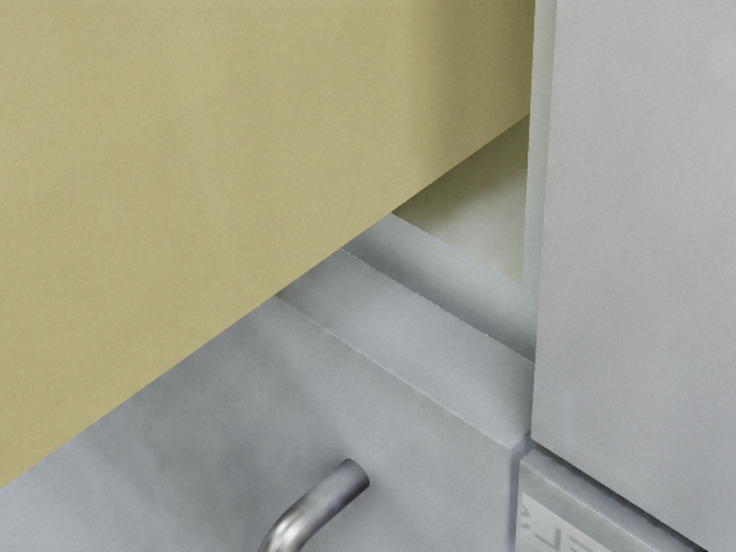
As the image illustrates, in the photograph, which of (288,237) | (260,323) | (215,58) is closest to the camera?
(215,58)

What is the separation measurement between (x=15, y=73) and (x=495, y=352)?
112mm

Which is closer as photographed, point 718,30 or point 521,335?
point 718,30

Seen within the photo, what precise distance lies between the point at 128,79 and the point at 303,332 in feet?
0.315

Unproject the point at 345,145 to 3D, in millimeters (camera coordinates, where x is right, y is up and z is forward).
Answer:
(-3, 20, 175)

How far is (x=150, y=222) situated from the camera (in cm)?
15.2

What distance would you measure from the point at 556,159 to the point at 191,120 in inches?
1.90

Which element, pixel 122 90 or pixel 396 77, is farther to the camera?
pixel 396 77

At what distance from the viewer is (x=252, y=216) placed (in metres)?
0.166

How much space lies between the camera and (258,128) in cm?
15.9

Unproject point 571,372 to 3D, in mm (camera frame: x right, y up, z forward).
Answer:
(31, -15, 174)

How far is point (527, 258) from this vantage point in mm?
204

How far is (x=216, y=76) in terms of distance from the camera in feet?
0.488

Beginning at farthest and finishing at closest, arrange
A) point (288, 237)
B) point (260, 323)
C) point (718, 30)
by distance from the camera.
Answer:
point (260, 323), point (288, 237), point (718, 30)

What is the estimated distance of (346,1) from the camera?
161mm

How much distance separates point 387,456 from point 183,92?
0.347 ft

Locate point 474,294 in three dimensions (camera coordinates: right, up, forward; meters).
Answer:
(0.021, -0.004, 0.221)

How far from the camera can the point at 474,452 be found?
0.204 meters

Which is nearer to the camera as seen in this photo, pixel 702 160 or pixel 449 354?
pixel 702 160

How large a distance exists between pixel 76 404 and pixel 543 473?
0.079m

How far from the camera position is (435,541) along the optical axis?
23.4 cm

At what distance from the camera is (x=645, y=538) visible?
0.593 feet
